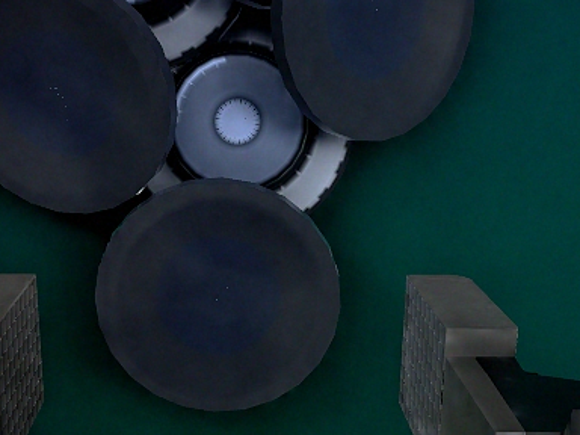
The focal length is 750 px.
Is the target, the spot at pixel [423, 5], left or right of where the fingers are? Format: JSON
=> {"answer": "right"}
Is the target, the spot at pixel [508, 268], left or right of where the fingers are? Format: JSON
=> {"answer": "right"}
Is the target, the spot at pixel [355, 32], left or right of where the fingers are? Format: JSON
=> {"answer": "right"}
To center the gripper's aim on the spot at pixel [355, 32], which vertical direction in the camera picture? Format: JSON
=> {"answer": "up"}
